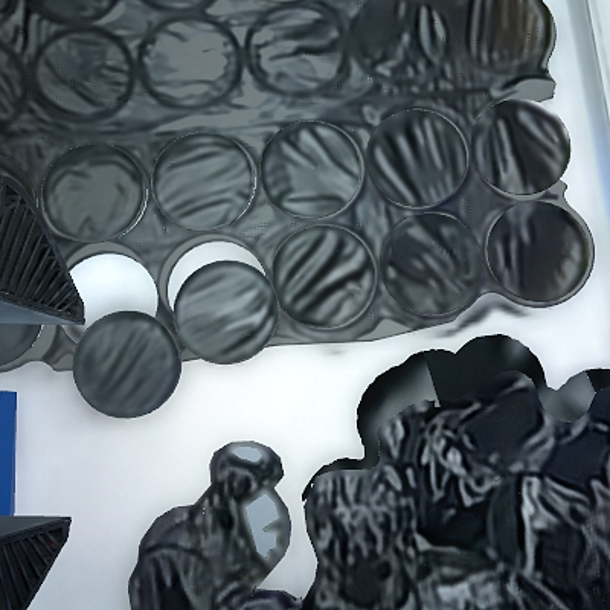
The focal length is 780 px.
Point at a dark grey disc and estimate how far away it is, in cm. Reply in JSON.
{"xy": [105, 372], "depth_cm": 28.3}
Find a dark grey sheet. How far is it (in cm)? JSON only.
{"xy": [8, 98], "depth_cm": 30.1}
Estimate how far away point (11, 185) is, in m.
0.154
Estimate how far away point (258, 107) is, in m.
0.303
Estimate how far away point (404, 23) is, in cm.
31.1
